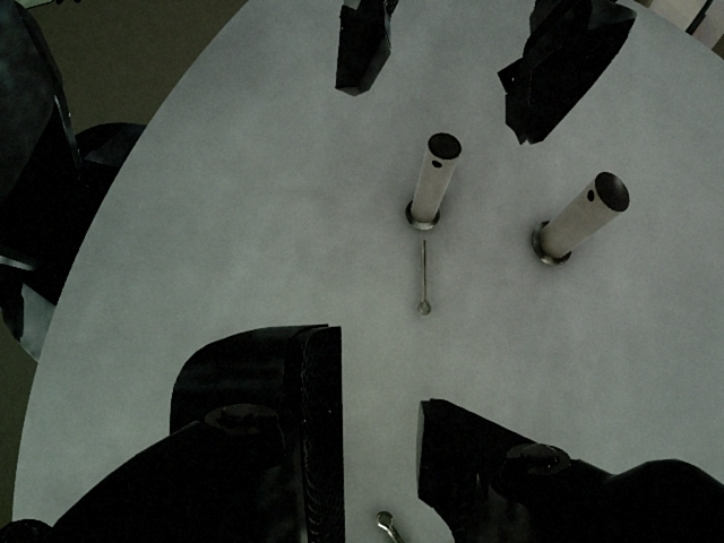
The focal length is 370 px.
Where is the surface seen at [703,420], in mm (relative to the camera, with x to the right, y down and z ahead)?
(230, 100, 157)

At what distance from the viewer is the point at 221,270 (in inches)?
7.43

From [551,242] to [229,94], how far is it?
229 millimetres

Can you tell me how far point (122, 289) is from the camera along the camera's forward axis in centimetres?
18.6

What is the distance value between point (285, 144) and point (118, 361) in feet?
0.536

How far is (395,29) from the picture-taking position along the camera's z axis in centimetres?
24.7

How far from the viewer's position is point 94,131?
0.703m

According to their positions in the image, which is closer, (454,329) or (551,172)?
(454,329)

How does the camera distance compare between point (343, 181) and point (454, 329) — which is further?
point (343, 181)

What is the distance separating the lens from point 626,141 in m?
0.218

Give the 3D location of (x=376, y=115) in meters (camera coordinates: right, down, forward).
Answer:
(0.009, -0.099, 0.219)

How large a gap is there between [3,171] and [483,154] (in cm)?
39.1

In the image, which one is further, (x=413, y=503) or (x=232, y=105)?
(x=232, y=105)

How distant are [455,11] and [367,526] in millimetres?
375

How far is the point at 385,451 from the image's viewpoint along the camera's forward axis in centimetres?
16.2

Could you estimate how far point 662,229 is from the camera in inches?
7.74

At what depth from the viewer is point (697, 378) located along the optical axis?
16.5cm

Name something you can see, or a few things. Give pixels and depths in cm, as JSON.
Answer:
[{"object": "silver cotter pin", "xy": [425, 293], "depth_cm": 18.1}, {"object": "metal pin", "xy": [598, 196], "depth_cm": 13.0}]
